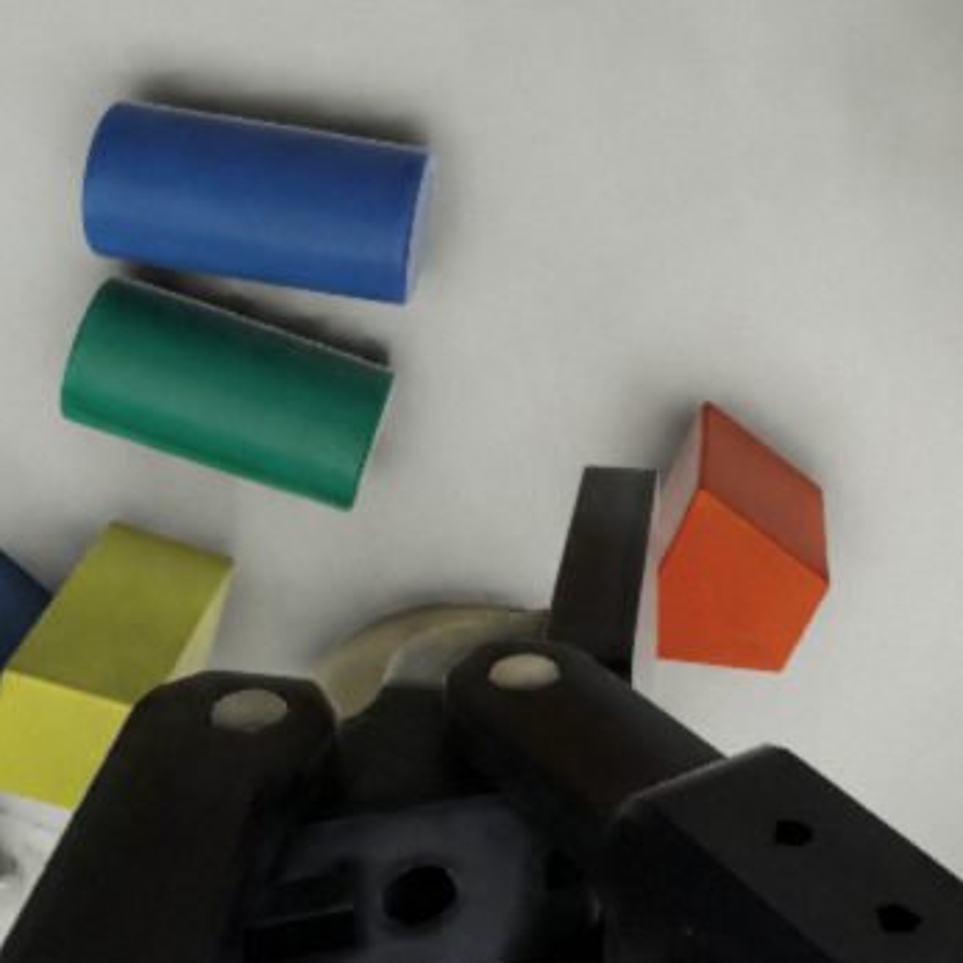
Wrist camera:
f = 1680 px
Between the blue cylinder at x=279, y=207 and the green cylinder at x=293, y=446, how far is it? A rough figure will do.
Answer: 5 cm
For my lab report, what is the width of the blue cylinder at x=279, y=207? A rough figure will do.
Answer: 3 cm
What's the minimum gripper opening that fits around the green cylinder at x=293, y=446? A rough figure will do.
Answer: 3 cm
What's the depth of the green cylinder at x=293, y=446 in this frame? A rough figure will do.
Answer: 33 cm
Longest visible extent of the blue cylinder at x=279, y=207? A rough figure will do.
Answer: 6 cm
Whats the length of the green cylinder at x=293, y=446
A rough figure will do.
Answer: 6 cm
